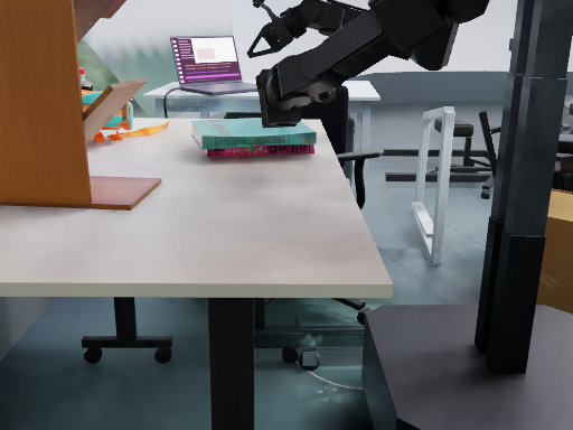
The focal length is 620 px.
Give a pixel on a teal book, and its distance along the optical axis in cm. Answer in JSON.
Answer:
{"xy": [235, 131], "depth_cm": 133.1}

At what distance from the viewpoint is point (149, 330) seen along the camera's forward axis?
2.168 meters

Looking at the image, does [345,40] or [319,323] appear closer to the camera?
[345,40]

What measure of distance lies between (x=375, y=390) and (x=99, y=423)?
743 millimetres

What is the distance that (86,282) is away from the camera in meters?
0.719

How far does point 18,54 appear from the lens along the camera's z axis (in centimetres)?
92.3

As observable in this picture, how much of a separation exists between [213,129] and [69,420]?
3.025ft

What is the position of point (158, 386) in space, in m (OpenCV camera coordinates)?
(-0.378, 0.507, 1.844)

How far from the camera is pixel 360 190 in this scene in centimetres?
198.6

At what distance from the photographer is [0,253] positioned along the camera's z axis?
2.632 feet

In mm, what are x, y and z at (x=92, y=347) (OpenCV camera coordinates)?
(-604, 412, 1943)

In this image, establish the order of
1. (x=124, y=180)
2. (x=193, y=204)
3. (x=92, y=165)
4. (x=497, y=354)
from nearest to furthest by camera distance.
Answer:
(x=193, y=204), (x=124, y=180), (x=92, y=165), (x=497, y=354)

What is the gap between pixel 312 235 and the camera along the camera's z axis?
880 mm

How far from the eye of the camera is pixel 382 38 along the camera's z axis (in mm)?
939

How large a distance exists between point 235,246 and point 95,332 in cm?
149.2

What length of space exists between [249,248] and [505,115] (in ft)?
2.820

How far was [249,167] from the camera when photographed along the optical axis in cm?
126.6

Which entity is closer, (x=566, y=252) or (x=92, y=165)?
(x=92, y=165)
